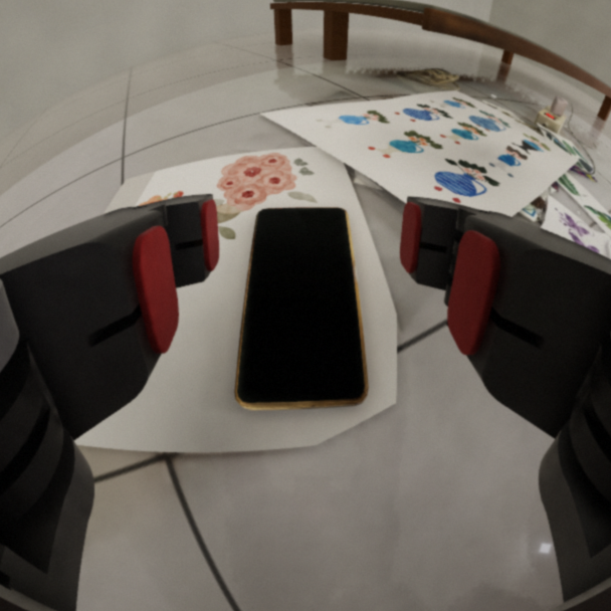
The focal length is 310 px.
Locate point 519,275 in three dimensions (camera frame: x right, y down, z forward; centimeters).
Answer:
(4.8, -0.7, 5.8)

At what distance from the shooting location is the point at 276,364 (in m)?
0.175

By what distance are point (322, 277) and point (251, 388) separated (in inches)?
3.49

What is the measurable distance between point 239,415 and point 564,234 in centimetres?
37.8

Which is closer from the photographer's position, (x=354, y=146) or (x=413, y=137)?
(x=354, y=146)

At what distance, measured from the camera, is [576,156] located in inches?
16.09

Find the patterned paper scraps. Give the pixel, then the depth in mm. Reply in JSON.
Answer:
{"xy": [529, 211], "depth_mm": 278}

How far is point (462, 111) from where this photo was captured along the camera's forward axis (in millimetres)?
449

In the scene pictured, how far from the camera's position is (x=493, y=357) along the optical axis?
0.067 meters

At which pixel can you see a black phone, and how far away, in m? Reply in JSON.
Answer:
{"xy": [297, 325], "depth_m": 0.189}

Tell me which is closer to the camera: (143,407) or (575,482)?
(575,482)

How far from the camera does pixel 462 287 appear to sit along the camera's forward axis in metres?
0.084

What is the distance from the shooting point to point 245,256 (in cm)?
23.5

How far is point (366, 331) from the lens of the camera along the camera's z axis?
19.8cm

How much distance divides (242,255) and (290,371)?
0.107 metres

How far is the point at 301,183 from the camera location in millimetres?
289

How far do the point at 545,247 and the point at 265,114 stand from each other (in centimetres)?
45.6

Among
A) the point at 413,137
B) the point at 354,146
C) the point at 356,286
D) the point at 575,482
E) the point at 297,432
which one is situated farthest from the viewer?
the point at 413,137

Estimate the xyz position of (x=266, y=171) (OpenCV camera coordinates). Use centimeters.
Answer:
(-4.1, -14.3, 30.3)
